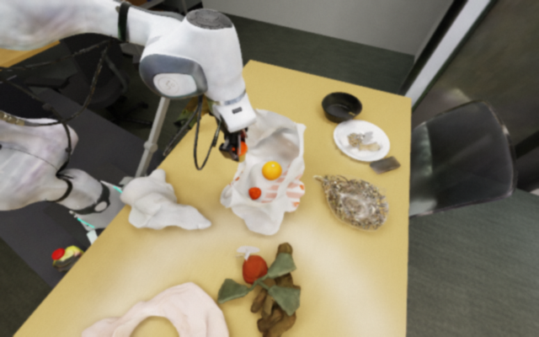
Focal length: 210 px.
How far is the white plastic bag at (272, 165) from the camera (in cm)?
66.2
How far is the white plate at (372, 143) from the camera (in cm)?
84.4
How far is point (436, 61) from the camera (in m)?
1.348
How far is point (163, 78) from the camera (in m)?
0.348
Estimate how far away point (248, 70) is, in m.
1.181
